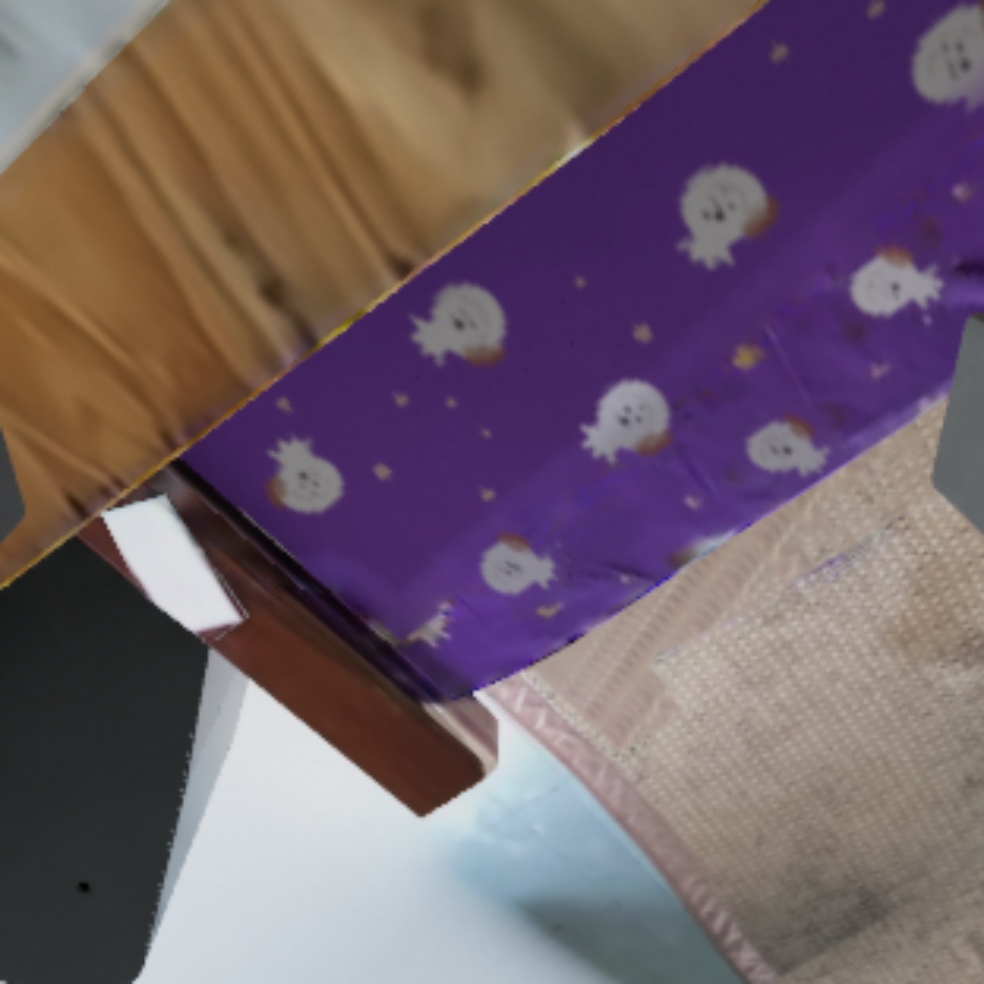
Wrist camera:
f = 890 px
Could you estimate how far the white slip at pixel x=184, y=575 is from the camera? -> 51 centimetres.
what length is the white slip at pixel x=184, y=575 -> 10 centimetres.
